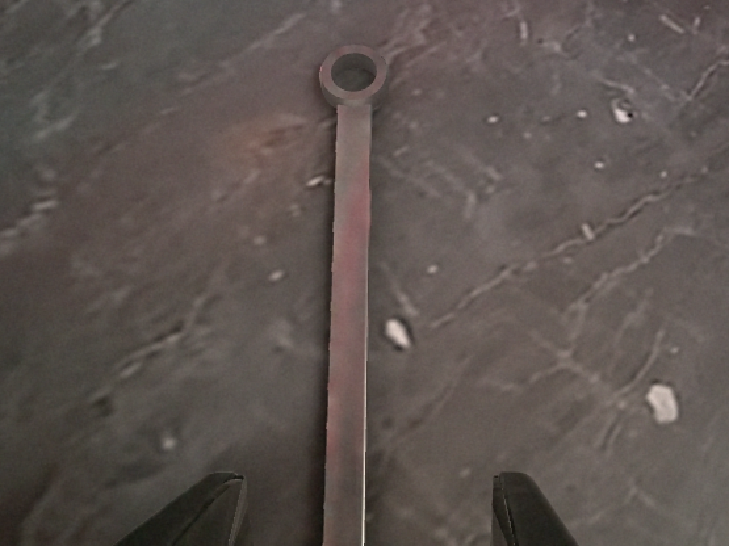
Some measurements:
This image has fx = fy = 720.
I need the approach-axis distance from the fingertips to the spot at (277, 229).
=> Roughly 8.4 centimeters.
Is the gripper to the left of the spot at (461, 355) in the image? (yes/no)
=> Yes.
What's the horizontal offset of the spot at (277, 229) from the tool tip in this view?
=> That's 2.7 centimeters to the left.
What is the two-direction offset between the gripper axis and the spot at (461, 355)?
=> The gripper should go 1.6 centimeters to the right and 1.4 centimeters down.
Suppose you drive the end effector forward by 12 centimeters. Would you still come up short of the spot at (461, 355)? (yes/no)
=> No.
